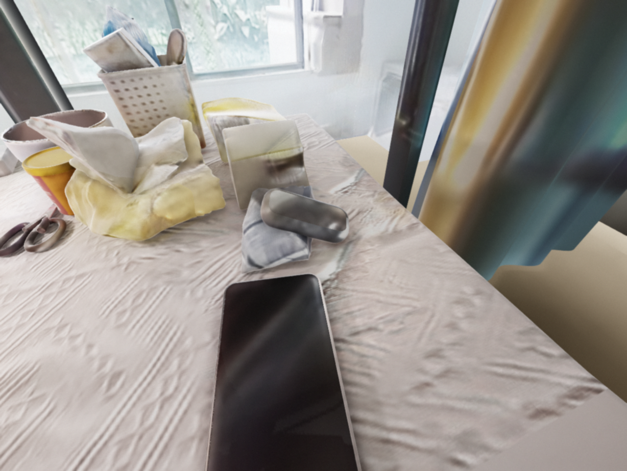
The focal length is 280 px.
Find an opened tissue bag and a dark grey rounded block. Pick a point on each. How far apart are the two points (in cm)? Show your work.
Opened tissue bag: pixel (141, 215), depth: about 25.8 cm
Dark grey rounded block: pixel (282, 215), depth: about 24.7 cm
Difference in the image plane: about 13.2 cm
Depth difference = 25.8 - 24.7 = 1.1 cm
Distance = sqrt(difference in the image plane^2 + depth difference^2) = sqrt(13.2^2 + 1.1^2) = 13.2 cm
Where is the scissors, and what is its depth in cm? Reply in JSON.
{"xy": [34, 225], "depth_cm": 29.8}
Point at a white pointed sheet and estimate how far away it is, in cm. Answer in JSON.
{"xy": [108, 163], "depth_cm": 23.3}
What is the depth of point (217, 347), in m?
0.189
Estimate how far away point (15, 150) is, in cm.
32.1
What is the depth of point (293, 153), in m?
0.274
